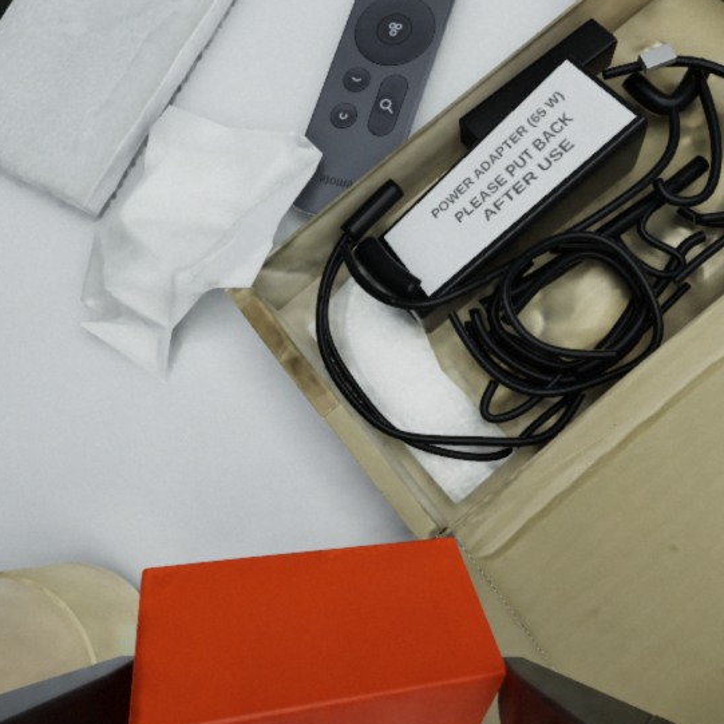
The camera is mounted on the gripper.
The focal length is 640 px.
Between the large red block at [331, 701] and the white slab at [99, 46], the lens is nearest to the large red block.
Between the power adapter at [505, 193] and the white crumpled tissue at [165, 232], the lens is nearest to the power adapter.
Between point [711, 602] and point [305, 663], the lens is nearest to point [305, 663].
Between point [538, 309] and point [277, 644], the lens is nearest to point [277, 644].
Between point [95, 708] and point [588, 307], the lens is nearest to point [95, 708].
The real-world distance between the large red block at [331, 701] and the white crumpled tissue at [165, 232] is approximately 24.4 cm.
Between the power adapter at [505, 193] and the white slab at [99, 46], the distance is 22.9 cm.
The distance from the camera to point [388, 299] is 24.5 cm.
